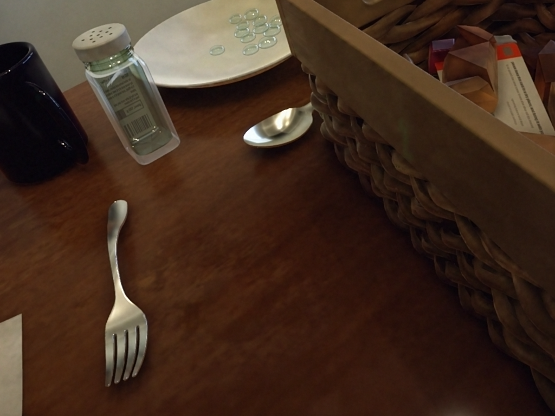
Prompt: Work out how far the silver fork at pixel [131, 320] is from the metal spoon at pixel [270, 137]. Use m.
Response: From the silver fork at pixel [131, 320] to the metal spoon at pixel [270, 137] it is 0.180 metres.

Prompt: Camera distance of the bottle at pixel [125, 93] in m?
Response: The depth of the bottle at pixel [125, 93] is 0.347 metres.

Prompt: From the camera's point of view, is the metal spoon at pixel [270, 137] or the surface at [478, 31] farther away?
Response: Looking at the surface at [478, 31] and the metal spoon at pixel [270, 137], the one further back is the metal spoon at pixel [270, 137].

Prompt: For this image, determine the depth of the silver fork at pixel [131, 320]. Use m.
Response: The silver fork at pixel [131, 320] sits 0.270 metres from the camera.

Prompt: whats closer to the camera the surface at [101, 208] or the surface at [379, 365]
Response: When the surface at [101, 208] and the surface at [379, 365] are compared by distance to the camera, the closer is the surface at [379, 365].

